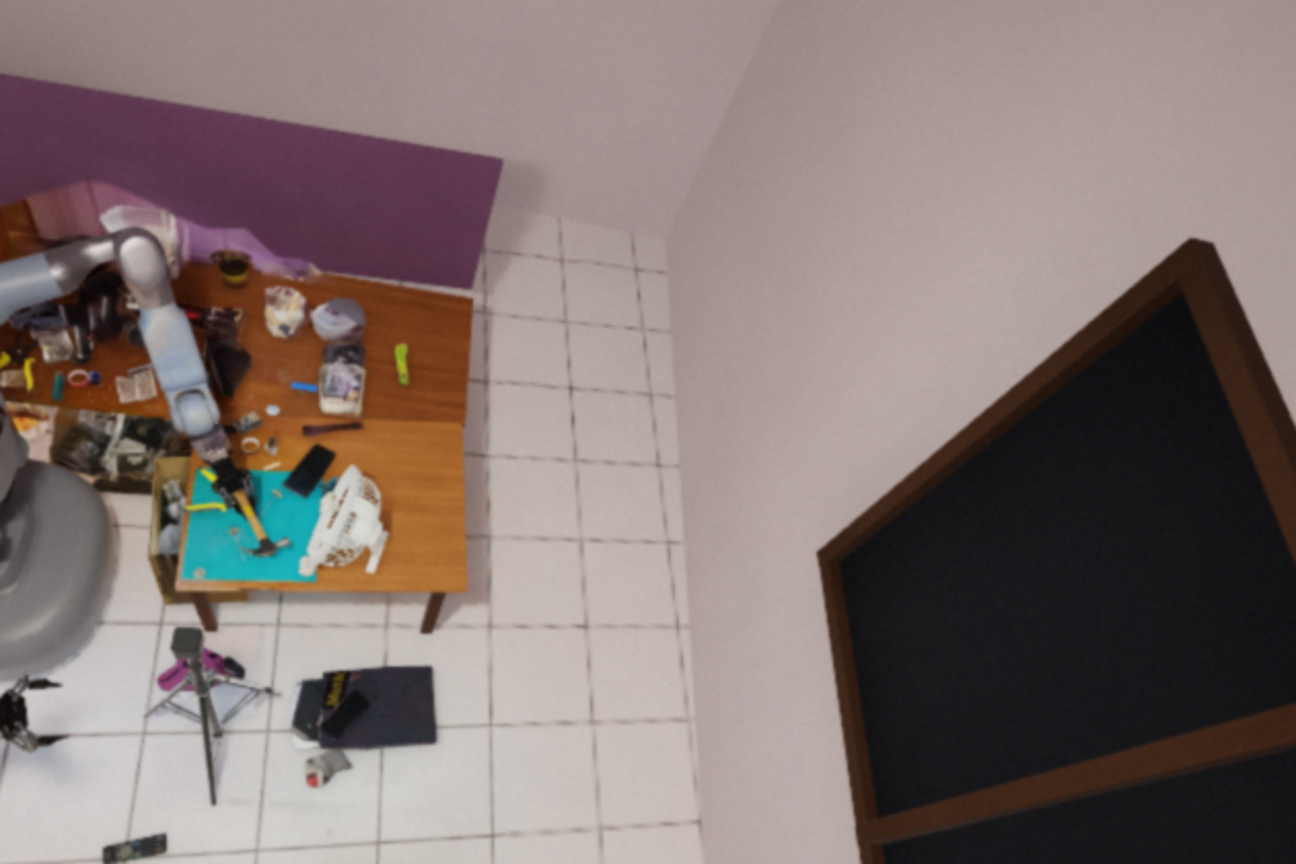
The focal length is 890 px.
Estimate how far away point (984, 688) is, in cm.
151.1
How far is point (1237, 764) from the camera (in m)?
1.07
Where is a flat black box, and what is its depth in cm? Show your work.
Position in the image: (398, 723)
Edge pixels: (377, 667), (377, 748)
Apparent size = 748 - 667 = 81 px
Real size ≈ 22.5 cm
Distance = focal length · real size / apparent size = 890 · 22.5 / 81 = 247.2 cm
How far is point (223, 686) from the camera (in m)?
2.43
